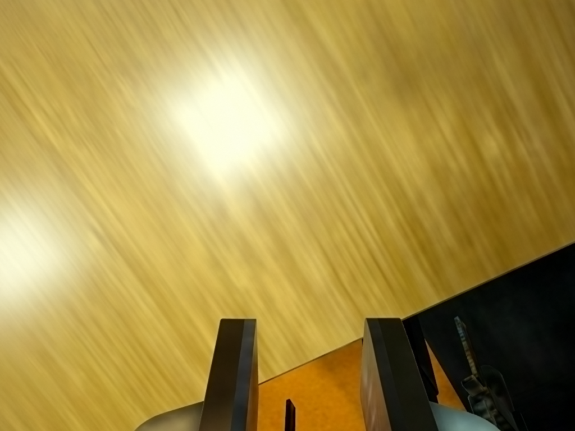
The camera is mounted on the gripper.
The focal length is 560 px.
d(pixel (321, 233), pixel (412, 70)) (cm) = 10.3
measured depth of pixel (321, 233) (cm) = 32.8
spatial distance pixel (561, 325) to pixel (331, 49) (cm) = 110.7
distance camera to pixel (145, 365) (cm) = 36.9
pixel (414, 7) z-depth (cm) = 28.4
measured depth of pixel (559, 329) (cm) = 119.7
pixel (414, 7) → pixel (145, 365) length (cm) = 27.1
